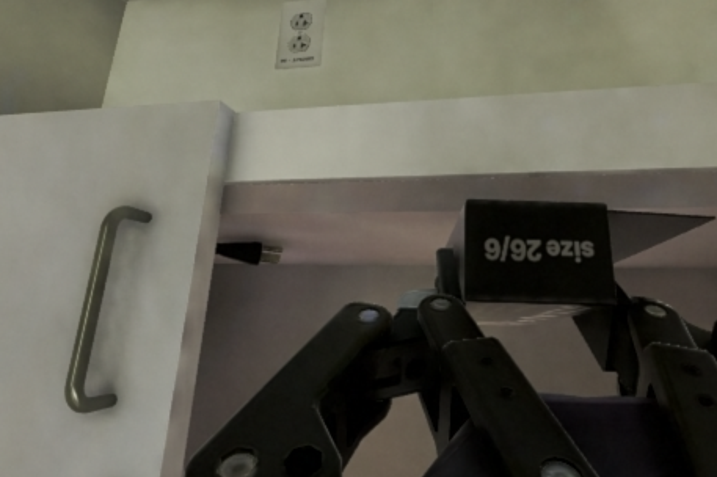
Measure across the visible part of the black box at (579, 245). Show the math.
Real size: about 3.4 cm
Edge pixels: (577, 315), (581, 202)
Size in pixels = sqrt((581 - 577)^2 + (315 - 202)^2) = 113 px
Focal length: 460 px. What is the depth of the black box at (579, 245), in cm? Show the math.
Distance = focal length * real size / size in pixels = 460 * 3.4 / 113 = 13.8 cm
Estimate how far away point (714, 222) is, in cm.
26.8
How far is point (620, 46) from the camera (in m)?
0.596
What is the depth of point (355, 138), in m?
0.288
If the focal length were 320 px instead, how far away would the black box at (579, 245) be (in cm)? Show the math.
Distance = focal length * real size / size in pixels = 320 * 3.4 / 113 = 9.6 cm
